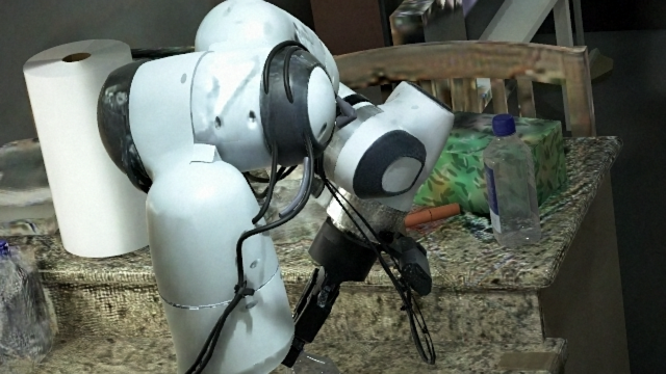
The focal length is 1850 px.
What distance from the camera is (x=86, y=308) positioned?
2725 mm

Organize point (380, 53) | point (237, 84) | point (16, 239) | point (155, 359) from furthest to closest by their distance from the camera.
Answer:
1. point (380, 53)
2. point (16, 239)
3. point (155, 359)
4. point (237, 84)

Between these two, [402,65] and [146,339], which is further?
[402,65]

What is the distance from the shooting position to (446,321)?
2.54 meters

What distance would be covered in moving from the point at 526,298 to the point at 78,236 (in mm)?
677

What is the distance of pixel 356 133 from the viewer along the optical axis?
199.3cm

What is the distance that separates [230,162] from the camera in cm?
163.5

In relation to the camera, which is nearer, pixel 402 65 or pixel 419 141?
pixel 419 141

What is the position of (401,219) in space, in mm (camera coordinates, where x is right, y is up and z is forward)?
(78, -37, 2111)

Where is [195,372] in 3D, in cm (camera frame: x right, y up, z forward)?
(-12.2, -16.4, 163.2)

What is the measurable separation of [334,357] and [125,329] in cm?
34.6

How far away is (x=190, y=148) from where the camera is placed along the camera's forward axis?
1622 mm

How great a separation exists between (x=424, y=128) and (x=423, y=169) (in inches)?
2.22

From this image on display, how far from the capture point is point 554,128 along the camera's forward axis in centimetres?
267.0

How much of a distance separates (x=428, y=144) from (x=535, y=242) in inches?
20.19

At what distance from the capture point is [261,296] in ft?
5.31

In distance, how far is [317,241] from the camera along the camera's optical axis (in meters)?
2.13
